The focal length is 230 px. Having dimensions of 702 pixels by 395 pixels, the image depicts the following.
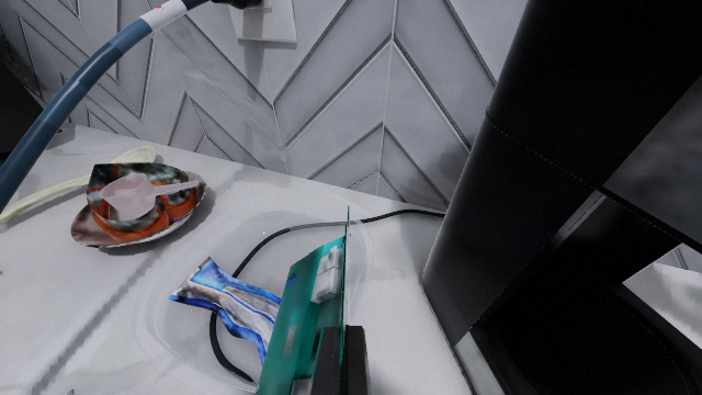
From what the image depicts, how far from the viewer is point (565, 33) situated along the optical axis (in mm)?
80

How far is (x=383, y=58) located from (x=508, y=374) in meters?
0.264

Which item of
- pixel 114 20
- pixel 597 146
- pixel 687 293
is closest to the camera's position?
pixel 597 146

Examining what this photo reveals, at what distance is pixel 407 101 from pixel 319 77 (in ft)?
0.331

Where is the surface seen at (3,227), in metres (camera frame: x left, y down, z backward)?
(0.430, 0.037, -0.287)

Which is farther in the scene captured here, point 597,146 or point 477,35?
point 477,35

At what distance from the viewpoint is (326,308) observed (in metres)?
0.116

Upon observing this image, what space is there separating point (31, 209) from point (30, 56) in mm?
327

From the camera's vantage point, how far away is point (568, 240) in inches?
7.22

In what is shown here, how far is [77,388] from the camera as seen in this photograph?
0.560 ft

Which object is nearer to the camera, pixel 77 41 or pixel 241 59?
pixel 241 59

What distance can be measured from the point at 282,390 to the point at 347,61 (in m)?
0.261

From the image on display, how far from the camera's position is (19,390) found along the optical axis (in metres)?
0.170

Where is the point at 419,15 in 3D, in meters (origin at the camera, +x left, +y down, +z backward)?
(-0.058, -0.153, -0.196)

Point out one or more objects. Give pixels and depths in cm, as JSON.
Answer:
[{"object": "black power cord", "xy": [212, 336], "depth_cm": 19.3}, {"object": "cream ladle", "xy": [4, 216], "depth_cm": 27.8}, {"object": "dark blue cable", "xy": [159, 24], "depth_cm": 15.8}, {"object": "wrapped cereal bar", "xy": [256, 306], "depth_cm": 20.2}, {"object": "small dish", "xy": [82, 233], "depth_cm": 24.9}, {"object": "measuring scoop", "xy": [137, 189], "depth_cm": 26.1}]

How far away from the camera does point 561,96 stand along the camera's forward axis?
0.278ft

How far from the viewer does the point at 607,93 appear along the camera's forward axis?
0.072 meters

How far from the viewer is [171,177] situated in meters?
0.313
